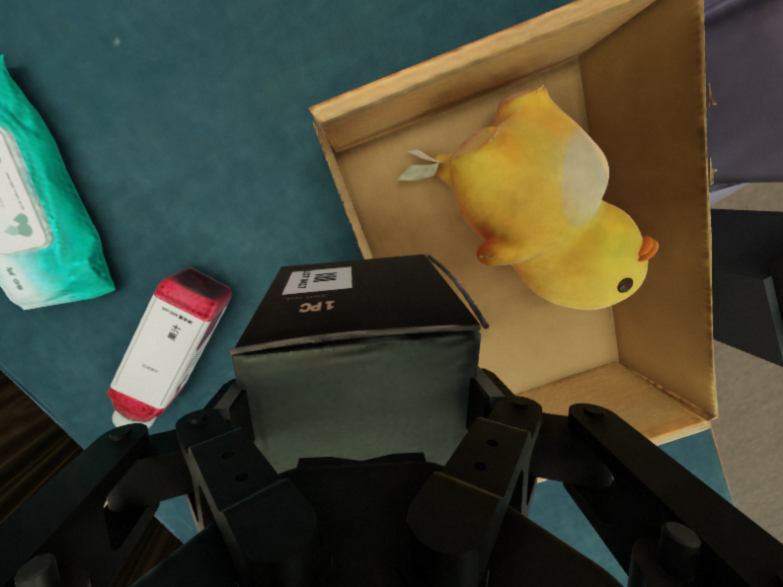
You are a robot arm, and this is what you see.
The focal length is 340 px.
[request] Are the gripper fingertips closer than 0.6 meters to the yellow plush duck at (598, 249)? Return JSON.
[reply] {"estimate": true}
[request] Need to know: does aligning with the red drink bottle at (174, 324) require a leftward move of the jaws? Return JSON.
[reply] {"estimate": true}
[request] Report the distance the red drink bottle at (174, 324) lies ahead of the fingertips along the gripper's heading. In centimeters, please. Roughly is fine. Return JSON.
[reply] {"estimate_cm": 16}
